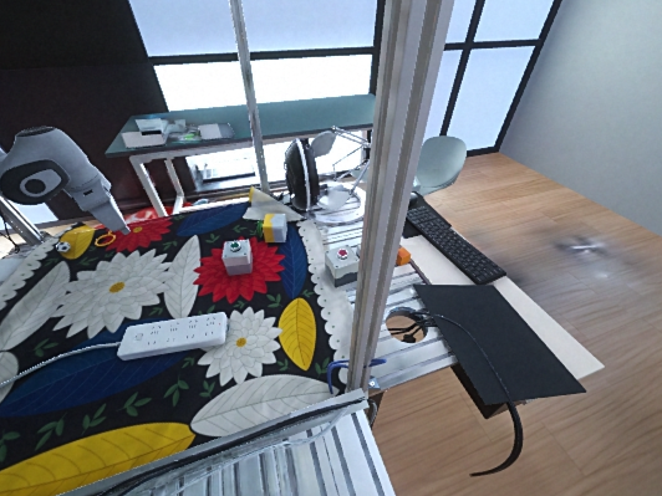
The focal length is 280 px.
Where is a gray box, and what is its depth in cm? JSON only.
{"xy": [346, 272], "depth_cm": 74.8}
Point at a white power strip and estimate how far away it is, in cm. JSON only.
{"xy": [198, 328], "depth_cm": 65.0}
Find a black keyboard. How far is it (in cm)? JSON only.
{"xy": [468, 256], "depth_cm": 83.7}
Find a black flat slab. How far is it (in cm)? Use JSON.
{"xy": [517, 338], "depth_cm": 63.4}
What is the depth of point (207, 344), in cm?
63.7
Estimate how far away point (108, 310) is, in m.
0.73
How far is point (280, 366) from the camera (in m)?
0.61
